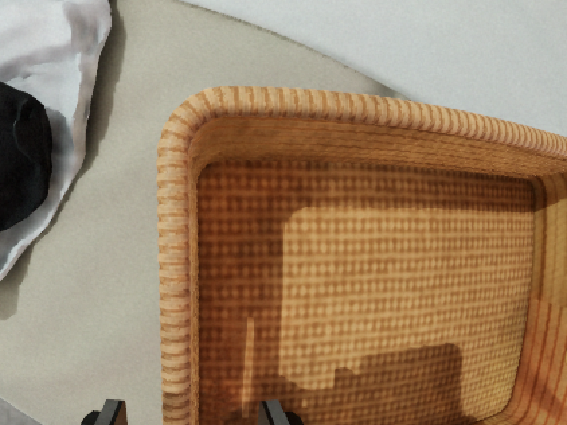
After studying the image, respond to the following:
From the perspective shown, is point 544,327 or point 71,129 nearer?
point 71,129

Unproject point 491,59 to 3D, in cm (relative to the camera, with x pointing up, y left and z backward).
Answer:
(16.6, -24.1, -34.1)

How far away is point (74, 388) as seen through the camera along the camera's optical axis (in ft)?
0.831

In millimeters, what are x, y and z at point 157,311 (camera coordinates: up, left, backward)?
(-78, 97, -264)

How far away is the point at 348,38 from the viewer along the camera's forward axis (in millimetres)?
299

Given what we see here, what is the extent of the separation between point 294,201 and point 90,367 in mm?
220

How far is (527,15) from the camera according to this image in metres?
0.377

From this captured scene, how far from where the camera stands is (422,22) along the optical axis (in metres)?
0.319

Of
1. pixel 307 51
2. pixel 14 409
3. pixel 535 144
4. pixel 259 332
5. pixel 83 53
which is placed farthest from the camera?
pixel 14 409

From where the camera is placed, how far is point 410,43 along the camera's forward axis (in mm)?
315

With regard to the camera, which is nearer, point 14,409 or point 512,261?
point 512,261

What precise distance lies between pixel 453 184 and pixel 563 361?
0.749 feet

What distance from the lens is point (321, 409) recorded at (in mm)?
290

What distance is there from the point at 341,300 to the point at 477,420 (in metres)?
0.255

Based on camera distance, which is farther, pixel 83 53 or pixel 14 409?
pixel 14 409

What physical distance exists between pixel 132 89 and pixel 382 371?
32.5 centimetres

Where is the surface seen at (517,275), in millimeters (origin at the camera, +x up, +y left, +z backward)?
(-63, -265, -344)

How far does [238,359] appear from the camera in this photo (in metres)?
0.271

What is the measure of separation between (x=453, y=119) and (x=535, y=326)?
306mm

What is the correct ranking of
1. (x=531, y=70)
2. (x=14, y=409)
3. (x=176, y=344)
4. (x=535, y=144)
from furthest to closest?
(x=14, y=409) > (x=531, y=70) > (x=535, y=144) > (x=176, y=344)

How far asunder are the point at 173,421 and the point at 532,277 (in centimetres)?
39.5

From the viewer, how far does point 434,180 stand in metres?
0.313

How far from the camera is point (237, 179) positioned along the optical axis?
270 mm
